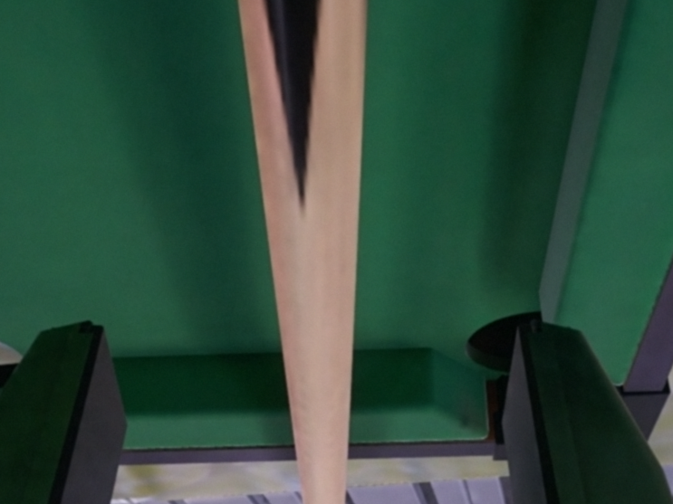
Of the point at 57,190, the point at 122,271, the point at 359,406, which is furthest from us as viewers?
the point at 359,406

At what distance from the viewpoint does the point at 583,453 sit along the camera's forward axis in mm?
111

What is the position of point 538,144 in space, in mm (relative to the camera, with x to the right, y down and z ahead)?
(38, -20, 197)

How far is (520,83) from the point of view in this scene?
0.183 meters

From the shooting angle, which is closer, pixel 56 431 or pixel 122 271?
pixel 56 431

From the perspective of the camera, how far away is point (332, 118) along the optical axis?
0.463 ft

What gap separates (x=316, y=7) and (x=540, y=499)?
0.061 meters

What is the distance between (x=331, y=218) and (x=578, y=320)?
79 millimetres

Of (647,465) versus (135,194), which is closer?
(647,465)

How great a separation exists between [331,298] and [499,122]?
4.5cm

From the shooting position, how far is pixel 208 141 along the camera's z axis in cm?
19.7

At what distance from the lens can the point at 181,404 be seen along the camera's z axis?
0.261 metres

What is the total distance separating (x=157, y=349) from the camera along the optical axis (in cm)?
26.6

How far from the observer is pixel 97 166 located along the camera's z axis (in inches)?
8.01

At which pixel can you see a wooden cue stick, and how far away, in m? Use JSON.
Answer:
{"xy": [304, 179], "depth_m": 0.151}

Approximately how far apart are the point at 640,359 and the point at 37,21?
0.143 metres

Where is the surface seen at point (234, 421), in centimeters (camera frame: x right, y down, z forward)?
(-2.5, 4.2, 26.1)

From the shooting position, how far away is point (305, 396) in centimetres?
21.7
